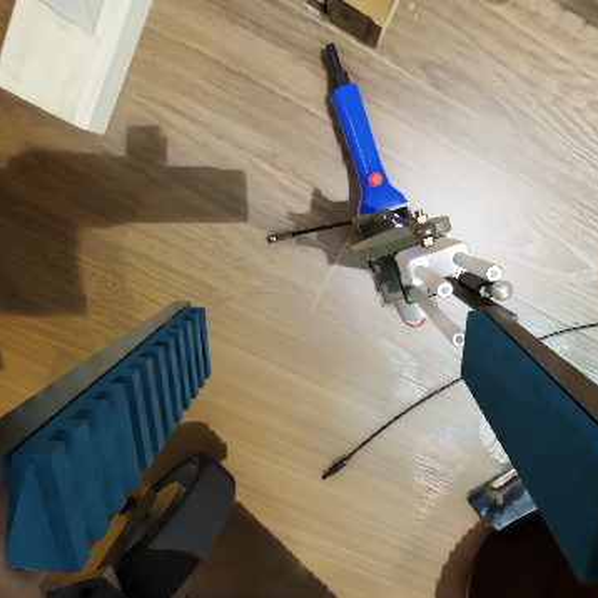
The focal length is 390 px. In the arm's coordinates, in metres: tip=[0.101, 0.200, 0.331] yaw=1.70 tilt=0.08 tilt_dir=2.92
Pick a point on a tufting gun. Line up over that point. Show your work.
Tufting gun: pixel (415, 273)
Going straight down, the gripper lands at: (333, 233)
Gap right in the image ≈ 0.045 m
Gap up in the image ≈ -0.006 m
Image right, in the arm's axes = (cos(yaw), sin(yaw)) = (cos(1.70), sin(1.70)) = (-0.129, 0.992)
Image up, in the arm's axes = (-sin(yaw), cos(yaw)) = (-0.992, -0.129)
Move = gap right × image right + gap up × image up = 0.045 × (-0.129, 0.992) + (-0.006) × (-0.992, -0.129) = (0.000, 0.045) m
New position = tip + move = (0.101, 0.200) + (0.000, 0.045) = (0.101, 0.245) m
Length of the move = √(0.000² + 0.045²) = 0.045 m
Lined up to begin with (within 0.02 m)? 0.045 ≥ 0.02, so no
